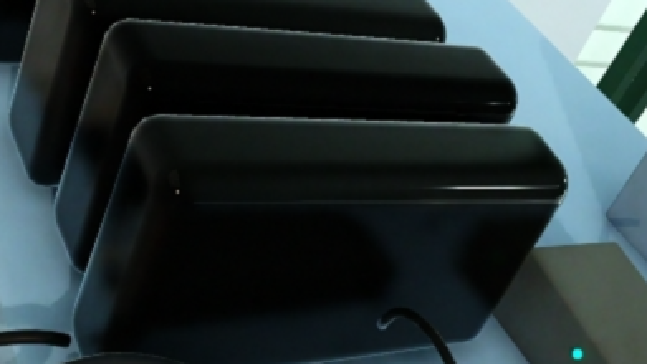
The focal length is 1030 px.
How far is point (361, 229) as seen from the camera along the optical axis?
0.37 metres

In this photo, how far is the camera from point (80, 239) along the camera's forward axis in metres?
0.40

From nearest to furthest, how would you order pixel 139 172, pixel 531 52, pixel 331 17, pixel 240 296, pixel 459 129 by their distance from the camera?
1. pixel 139 172
2. pixel 240 296
3. pixel 459 129
4. pixel 331 17
5. pixel 531 52

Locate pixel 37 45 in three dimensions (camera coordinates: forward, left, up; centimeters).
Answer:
(43.4, 12.2, 5.8)

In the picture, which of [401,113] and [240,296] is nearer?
[240,296]

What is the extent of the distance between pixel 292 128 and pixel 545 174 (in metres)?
0.12

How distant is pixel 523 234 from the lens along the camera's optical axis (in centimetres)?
42.7

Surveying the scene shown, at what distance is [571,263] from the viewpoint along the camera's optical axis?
48.1 cm

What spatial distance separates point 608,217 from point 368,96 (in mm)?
254

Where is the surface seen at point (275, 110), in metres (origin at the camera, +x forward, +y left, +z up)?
(0.394, 0.018, 0.028)

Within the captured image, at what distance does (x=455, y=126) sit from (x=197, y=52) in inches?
4.24

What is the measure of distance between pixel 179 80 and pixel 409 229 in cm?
10.1

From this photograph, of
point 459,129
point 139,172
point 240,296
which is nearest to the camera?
point 139,172

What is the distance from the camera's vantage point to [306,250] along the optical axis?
0.36 m

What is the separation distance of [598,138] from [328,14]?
305mm

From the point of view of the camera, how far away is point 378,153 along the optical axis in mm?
372

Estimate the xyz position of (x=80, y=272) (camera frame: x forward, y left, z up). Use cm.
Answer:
(41.3, 9.8, -3.6)

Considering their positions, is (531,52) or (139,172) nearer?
(139,172)

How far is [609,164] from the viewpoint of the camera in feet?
2.21

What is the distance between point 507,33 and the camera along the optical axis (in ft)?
2.58

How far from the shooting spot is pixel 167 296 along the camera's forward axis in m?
0.34

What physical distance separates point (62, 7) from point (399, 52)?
0.14 m

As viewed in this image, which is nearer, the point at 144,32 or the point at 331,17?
the point at 144,32
